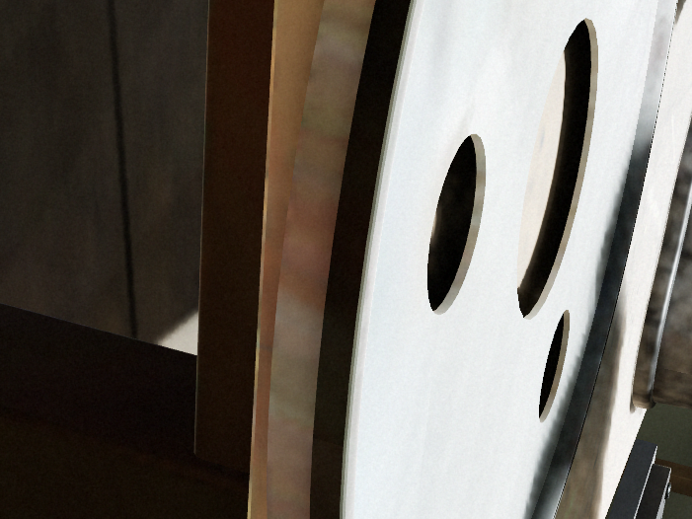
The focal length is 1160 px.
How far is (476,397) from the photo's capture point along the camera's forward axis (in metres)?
0.161

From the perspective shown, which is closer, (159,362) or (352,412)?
(352,412)

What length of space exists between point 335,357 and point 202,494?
6.21 inches

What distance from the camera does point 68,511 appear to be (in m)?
0.265

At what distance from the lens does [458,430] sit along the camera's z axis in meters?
0.155

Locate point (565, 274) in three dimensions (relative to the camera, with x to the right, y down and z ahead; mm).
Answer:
(39, 3, 210)

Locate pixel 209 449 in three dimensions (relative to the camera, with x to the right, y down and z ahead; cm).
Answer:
(-2.9, 4.1, 24.9)

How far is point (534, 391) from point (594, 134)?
0.047 m

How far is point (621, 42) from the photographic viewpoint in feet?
0.705

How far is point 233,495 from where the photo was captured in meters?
0.244

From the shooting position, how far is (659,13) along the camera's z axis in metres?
0.251

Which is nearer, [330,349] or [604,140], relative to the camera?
[330,349]

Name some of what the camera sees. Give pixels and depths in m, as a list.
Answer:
- round plate [371,396]: 0.115 m

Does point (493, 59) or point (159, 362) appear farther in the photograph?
point (159, 362)

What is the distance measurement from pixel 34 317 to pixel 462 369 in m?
0.188

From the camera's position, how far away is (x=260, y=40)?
215 millimetres

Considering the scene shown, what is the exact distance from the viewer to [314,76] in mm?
96

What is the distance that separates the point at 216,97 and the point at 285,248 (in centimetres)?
12.9
